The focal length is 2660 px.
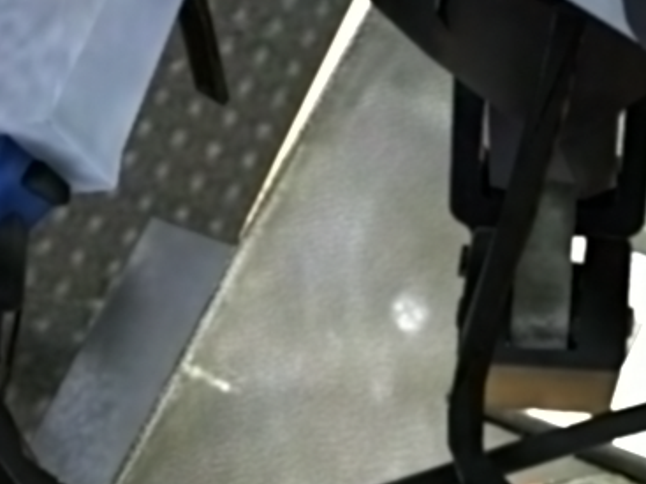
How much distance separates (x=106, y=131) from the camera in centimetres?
36.2

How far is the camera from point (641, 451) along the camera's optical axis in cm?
81.1

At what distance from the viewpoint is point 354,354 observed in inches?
33.79

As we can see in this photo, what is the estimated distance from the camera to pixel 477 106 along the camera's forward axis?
1.480 ft

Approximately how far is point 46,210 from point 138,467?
483 mm

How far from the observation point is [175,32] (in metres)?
1.874

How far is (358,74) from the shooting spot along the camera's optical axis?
914 millimetres

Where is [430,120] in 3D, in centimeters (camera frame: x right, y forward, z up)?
(3.6, 90.3, 4.1)

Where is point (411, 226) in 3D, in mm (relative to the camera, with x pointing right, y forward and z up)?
(29, 882, 5)

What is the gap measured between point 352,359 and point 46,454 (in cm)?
79.3

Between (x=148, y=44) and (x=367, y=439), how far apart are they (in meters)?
0.483

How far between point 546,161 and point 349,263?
513 mm

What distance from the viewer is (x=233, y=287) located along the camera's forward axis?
0.873 meters

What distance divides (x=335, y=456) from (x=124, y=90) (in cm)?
48.4

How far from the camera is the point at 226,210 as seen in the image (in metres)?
1.799

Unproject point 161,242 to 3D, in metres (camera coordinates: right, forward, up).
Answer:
(-0.103, 1.700, 0.000)

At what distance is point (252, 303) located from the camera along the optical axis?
0.869m

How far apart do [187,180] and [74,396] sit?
0.225m
